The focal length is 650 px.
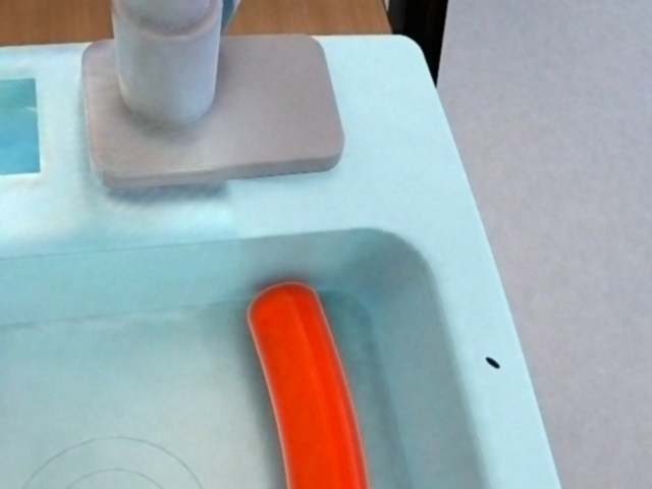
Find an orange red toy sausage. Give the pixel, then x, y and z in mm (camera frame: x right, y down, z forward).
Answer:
[313, 392], at (-4, 49, 216)

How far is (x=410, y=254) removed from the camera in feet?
0.69

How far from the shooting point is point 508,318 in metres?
0.21

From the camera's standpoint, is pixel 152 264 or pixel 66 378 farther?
pixel 66 378

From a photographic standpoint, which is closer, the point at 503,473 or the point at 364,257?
the point at 503,473

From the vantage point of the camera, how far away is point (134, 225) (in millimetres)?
192

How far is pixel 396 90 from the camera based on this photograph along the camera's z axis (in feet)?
0.75

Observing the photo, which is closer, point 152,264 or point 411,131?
point 152,264

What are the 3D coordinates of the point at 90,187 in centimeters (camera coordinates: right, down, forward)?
(-6.9, -1.7, 19.3)

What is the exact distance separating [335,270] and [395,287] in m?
0.02

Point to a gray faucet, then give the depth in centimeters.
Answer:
(299, 108), 20.9 centimeters

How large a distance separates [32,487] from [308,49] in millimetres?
171

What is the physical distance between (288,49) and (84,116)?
0.07 m

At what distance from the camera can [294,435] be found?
214 millimetres

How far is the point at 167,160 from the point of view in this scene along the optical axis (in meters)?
0.19

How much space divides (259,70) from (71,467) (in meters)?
0.14

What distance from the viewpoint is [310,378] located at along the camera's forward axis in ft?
0.71

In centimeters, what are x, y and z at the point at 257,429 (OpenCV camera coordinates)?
(-2.5, 6.6, 23.5)

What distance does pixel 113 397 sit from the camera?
0.23m
